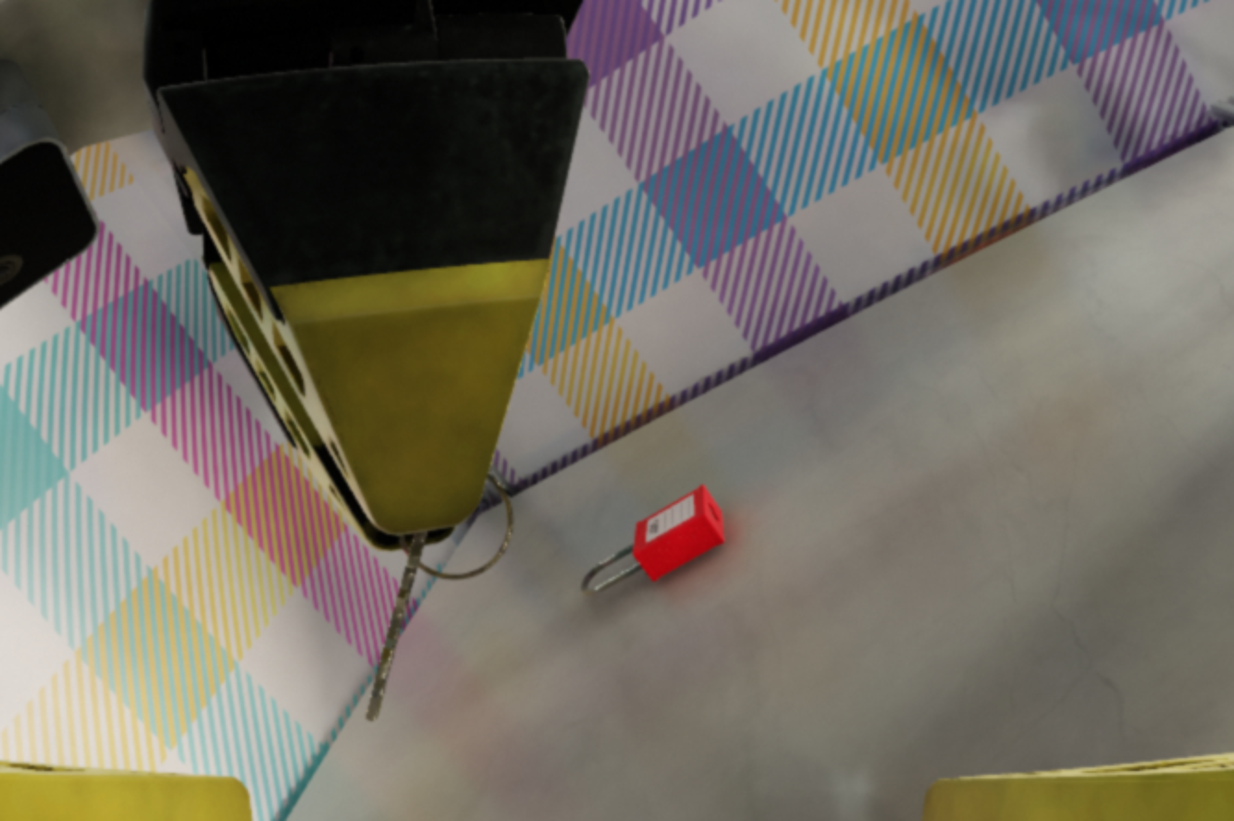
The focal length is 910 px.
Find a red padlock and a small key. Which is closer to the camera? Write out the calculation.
Red padlock: at (687, 537), depth: about 47.1 cm
Small key: at (415, 551), depth: about 13.3 cm
Comparison: 13.3 < 47.1
Closer to the camera: small key
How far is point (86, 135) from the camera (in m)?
0.15
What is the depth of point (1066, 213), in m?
0.55
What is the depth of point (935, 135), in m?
0.62
